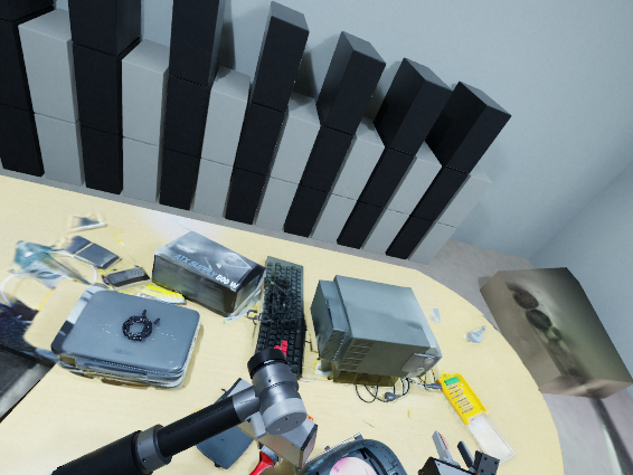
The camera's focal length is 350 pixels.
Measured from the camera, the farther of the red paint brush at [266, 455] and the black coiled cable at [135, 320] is the black coiled cable.
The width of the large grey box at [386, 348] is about 31.7 cm.
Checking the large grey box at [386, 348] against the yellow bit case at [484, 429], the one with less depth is the large grey box.
